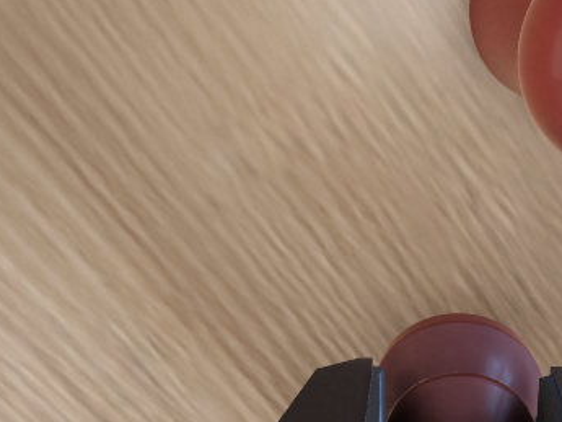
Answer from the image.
**is the camera less than 15 inches away from the spot at (373, 245)
[A] Yes
[B] No**
[A] Yes

**what is distance between the spot at (215, 414) and the spot at (383, 269)
[A] 4.0 inches
[B] 6.8 inches
[C] 2.4 inches
[D] 11.5 inches**
[C] 2.4 inches

**What distance separates the spot at (204, 30) from the camera?
[A] 23.0 inches
[B] 5.9 inches
[C] 11.7 inches
[D] 45.4 inches**
[B] 5.9 inches

**Camera distance of the spot at (383, 269)?
[A] 6.4 inches
[B] 3.1 inches**
[A] 6.4 inches

**What's the depth to the spot at (500, 395)?
[A] 4.6 inches
[B] 3.1 inches**
[A] 4.6 inches

**Please tell me the depth of the spot at (388, 52) as seen from the camera.
[A] 5.7 inches
[B] 11.5 inches**
[A] 5.7 inches

